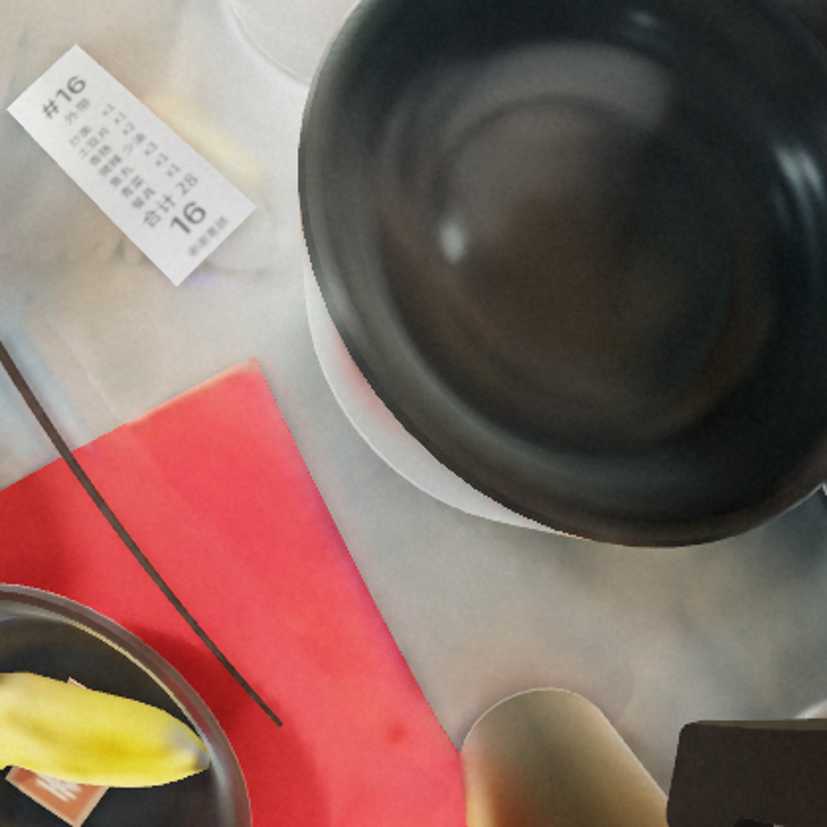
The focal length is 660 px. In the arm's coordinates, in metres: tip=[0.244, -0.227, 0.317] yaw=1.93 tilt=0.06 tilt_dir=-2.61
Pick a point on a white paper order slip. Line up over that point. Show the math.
White paper order slip: pixel (119, 147)
Spot straight below the gripper: (340, 536)
Offset right in the image ≈ -0.121 m
Offset up in the image ≈ 0.199 m
Image right, in the arm's axes = (cos(yaw), sin(yaw)) = (cos(1.93), sin(1.93)) = (-0.352, 0.936)
Image up, in the arm's axes = (-sin(yaw), cos(yaw)) = (-0.936, -0.352)
Move = offset right × image right + offset up × image up = -0.121 × (-0.352, 0.936) + 0.199 × (-0.936, -0.352) = (-0.144, -0.183) m
Target = tip + move = (0.244, -0.227) + (-0.144, -0.183) = (0.100, -0.410) m
Distance to move = √((-0.144)² + (-0.183)²) = 0.233 m
Lined up before the move (within 0.02 m)? 0.233 ≥ 0.02, so no
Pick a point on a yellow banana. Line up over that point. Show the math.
Yellow banana: pixel (101, 743)
Spot straight below the gripper: (340, 536)
Offset right in the image ≈ -0.106 m
Offset up in the image ≈ -0.098 m
Image right, in the arm's axes = (cos(yaw), sin(yaw)) = (cos(1.93), sin(1.93)) = (-0.352, 0.936)
Image up, in the arm's axes = (-sin(yaw), cos(yaw)) = (-0.936, -0.352)
Move = offset right × image right + offset up × image up = -0.106 × (-0.352, 0.936) + (-0.098) × (-0.936, -0.352) = (0.129, -0.065) m
Target = tip + move = (0.244, -0.227) + (0.129, -0.065) = (0.373, -0.292) m
Distance to move = √(0.129² + (-0.065)²) = 0.144 m
Lined up before the move (within 0.02 m)? 0.144 ≥ 0.02, so no
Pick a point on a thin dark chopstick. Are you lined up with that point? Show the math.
Thin dark chopstick: pixel (93, 496)
Spot straight below the gripper: (340, 536)
Offset right in the image ≈ -0.119 m
Offset up in the image ≈ 0.015 m
Image right, in the arm's axes = (cos(yaw), sin(yaw)) = (cos(1.93), sin(1.93)) = (-0.352, 0.936)
Image up, in the arm's axes = (-sin(yaw), cos(yaw)) = (-0.936, -0.352)
Move = offset right × image right + offset up × image up = -0.119 × (-0.352, 0.936) + 0.015 × (-0.936, -0.352) = (0.028, -0.117) m
Target = tip + move = (0.244, -0.227) + (0.028, -0.117) = (0.272, -0.344) m
Distance to move = √(0.028² + (-0.117)²) = 0.120 m
Lined up (within 0.02 m)? 0.120 ≥ 0.02, so no
